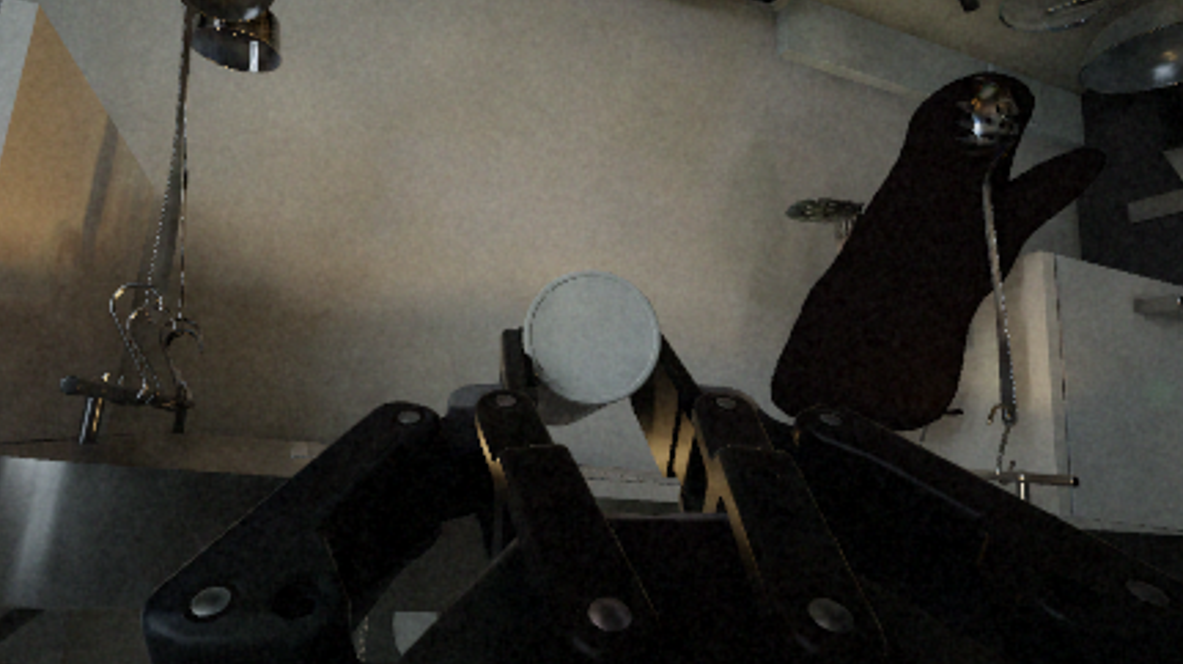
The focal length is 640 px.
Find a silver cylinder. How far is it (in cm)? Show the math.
Pixel: (594, 327)
Endpoints: (577, 272), (607, 405)
Size in the image = sqrt((607 - 577)^2 + (405 - 272)^2) = 136 px
Physical size: about 3.3 cm
Distance = focal length * physical size / size in the image = 640 * 3.3 / 136 = 15.5 cm
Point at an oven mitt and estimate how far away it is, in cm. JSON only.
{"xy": [898, 286], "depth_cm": 68.6}
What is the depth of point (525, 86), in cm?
85.6
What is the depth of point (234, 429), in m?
0.683
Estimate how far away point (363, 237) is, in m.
0.757
